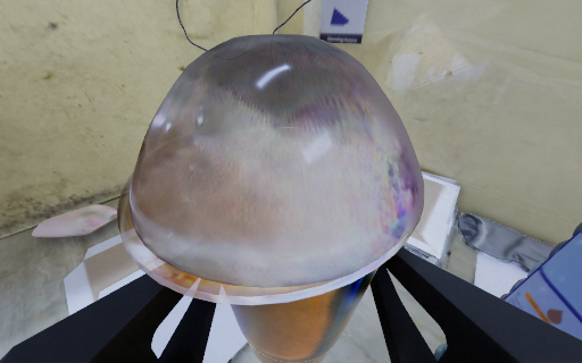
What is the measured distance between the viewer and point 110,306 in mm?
54

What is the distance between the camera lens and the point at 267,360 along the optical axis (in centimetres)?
10.8

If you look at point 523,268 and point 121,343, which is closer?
point 121,343

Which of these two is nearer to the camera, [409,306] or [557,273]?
[557,273]

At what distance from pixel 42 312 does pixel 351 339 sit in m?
0.366

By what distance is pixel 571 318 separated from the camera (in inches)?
3.91

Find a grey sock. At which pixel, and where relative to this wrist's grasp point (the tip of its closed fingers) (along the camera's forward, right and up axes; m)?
(481, 237), offset (0.239, 0.313, -0.064)

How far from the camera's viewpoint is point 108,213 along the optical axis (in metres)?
0.367

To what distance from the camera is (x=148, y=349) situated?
0.056 metres

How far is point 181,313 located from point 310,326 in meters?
0.249

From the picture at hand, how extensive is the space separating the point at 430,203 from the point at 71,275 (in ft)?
1.798

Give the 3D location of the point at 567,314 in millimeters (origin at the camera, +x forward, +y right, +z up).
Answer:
(101, 129, -62)

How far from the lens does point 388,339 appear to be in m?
0.090

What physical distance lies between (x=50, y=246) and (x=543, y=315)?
1.821 ft

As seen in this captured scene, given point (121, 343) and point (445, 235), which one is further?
point (445, 235)

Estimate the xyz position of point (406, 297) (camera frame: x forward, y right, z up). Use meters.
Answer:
(0.282, 0.151, -0.152)

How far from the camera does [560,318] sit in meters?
0.103

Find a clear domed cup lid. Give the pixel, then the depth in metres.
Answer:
[274, 163], 0.036 metres

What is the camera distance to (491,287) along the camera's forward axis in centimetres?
29.3
